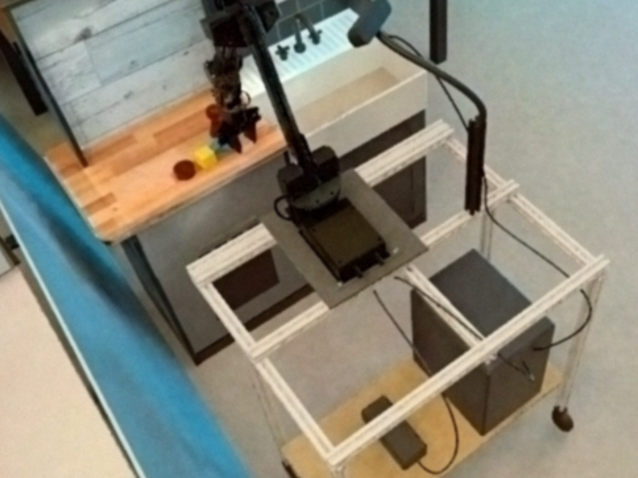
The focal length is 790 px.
Of the two, point (174,306) and point (484,356), the farther is point (174,306).
The camera is separated from point (568,435) by 5 ft.
Measured from the camera, the farther of point (272,165) and point (543,241) is point (543,241).
Along the camera's viewing axis, point (624,225) is 7 ft out.
The z-distance from the camera to point (546,456) is 5 ft.
Taking depth into account, point (624,225) and point (546,456) are 2 ft apart.
